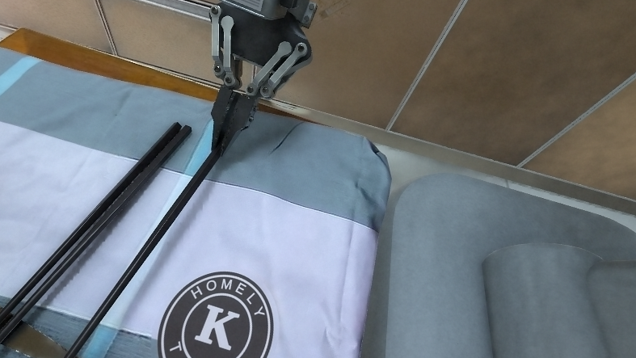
Q: Judge whether the black chopstick seen at (87, 333) lies more than 40 cm away from the camera. (yes/no)
A: No.
Q: So how much further back is the point at (414, 271) than the point at (305, 190), then? Measure in centimetres.
A: 17.1
Q: Out of the point at (384, 309) and the point at (349, 215), which is closer in?
A: point at (349, 215)
Q: Need the farther of the point at (294, 225) and the point at (465, 186) from the camera.
A: point at (465, 186)
Q: How far is the point at (513, 214) from me, looking through this camera? Measure in centimetres.
A: 56.6
Q: Using depth, how far is the point at (414, 271) from the black chopstick seen at (87, 333)? Measure in centimetres.
A: 40.7
Q: Judging from the image, how far is the point at (465, 186) from the point at (384, 309)? Measure in centimetres.
A: 28.4
